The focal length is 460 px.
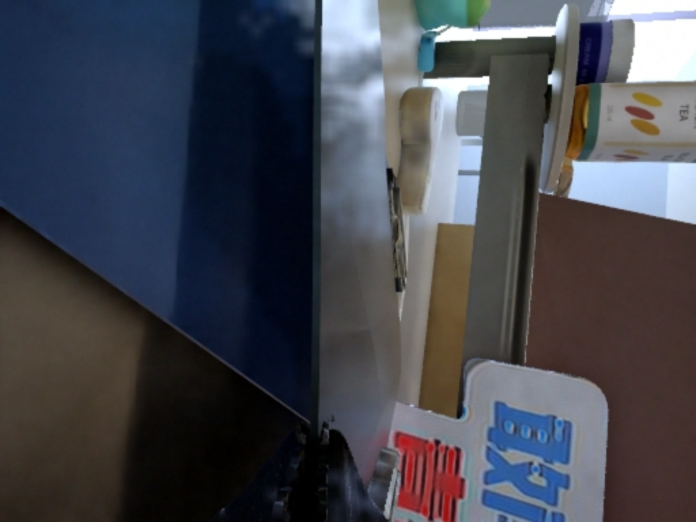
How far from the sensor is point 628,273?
1.433 feet

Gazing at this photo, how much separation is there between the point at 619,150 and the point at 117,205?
44.0 centimetres

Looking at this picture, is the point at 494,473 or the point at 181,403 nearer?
the point at 181,403

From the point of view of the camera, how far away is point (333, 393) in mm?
115

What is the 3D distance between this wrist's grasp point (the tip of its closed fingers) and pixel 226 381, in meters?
0.079

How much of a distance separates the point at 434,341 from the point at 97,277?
2.272 feet

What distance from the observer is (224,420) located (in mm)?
183

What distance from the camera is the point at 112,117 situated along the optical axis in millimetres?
104

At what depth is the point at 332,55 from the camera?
12.1cm

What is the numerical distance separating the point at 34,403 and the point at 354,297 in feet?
0.289

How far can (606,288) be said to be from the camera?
0.440 metres

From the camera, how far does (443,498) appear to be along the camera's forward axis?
1.381ft

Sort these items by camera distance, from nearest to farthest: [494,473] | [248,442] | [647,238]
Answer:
[248,442] → [494,473] → [647,238]

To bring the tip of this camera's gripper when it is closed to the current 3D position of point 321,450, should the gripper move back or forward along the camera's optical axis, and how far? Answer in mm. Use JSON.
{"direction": "back", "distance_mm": 19}

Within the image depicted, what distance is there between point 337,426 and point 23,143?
3.66 inches

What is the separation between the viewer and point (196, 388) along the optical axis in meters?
0.163

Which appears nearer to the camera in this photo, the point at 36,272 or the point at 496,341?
the point at 36,272

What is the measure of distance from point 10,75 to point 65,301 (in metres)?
0.051

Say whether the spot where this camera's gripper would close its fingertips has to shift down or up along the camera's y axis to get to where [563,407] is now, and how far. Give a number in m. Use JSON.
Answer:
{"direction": "down", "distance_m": 0.079}

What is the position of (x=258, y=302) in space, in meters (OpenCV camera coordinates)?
(-0.034, 0.016, 0.178)

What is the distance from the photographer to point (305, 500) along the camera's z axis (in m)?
0.096

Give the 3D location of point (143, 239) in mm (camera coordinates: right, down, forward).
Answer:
(-51, -5, 115)

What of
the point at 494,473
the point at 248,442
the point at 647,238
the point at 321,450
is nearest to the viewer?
the point at 321,450

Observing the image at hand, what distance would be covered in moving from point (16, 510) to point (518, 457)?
391 millimetres

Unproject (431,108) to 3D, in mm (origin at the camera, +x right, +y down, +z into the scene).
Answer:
(76, -140, 423)

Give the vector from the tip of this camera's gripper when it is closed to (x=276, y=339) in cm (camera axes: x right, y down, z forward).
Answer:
(-2.3, -1.2, 8.2)
